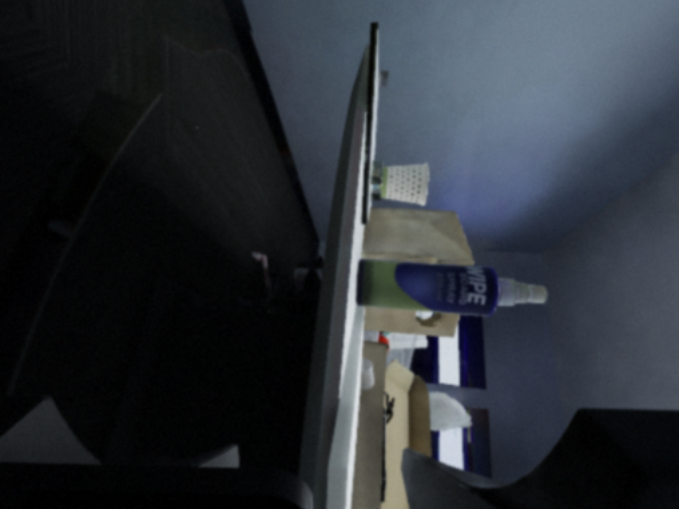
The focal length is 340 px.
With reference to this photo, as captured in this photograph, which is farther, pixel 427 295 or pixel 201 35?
pixel 201 35

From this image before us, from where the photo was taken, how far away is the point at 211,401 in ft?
3.901

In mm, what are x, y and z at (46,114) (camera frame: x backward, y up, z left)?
(-773, 335, 701)

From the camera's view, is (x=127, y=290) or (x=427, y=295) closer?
(x=427, y=295)

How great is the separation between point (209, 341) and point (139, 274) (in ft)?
1.138

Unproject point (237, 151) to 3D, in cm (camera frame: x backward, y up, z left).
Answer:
(-187.4, 58.1, 58.0)

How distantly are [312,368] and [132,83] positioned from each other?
47.07 inches

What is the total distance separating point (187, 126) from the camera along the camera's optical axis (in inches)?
53.86

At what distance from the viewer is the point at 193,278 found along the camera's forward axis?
1.495 metres

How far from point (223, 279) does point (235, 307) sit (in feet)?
0.868

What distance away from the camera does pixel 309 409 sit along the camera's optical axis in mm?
241

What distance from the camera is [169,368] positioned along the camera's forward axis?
1.239 m

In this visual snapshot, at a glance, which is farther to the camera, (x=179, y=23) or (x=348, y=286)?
(x=179, y=23)

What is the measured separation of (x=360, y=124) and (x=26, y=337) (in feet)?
3.054

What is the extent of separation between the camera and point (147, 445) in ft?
3.780

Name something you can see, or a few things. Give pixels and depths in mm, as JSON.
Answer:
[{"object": "white rectangular slab", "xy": [344, 426], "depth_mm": 189}, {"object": "whiteboard spray bottle", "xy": [390, 285], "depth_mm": 340}, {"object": "small whiteboard", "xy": [369, 142], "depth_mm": 353}]

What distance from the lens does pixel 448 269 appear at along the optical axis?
34.7 centimetres

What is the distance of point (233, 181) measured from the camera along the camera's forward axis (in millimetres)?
1847
